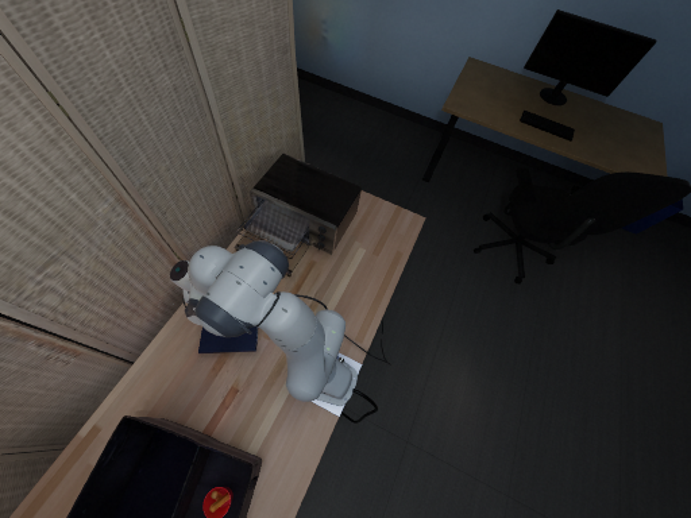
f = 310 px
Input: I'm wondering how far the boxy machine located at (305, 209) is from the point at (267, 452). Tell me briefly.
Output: Around 0.89 meters.
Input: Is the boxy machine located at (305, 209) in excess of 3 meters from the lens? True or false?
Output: false
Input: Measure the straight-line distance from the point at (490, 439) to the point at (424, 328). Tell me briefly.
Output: 0.73 meters
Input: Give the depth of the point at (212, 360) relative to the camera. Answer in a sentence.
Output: I'd say 1.16 meters.
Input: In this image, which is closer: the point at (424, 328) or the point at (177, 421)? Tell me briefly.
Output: The point at (177, 421), by the look of it.
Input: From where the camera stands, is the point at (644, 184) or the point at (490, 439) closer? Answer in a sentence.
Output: The point at (644, 184) is nearer the lens.
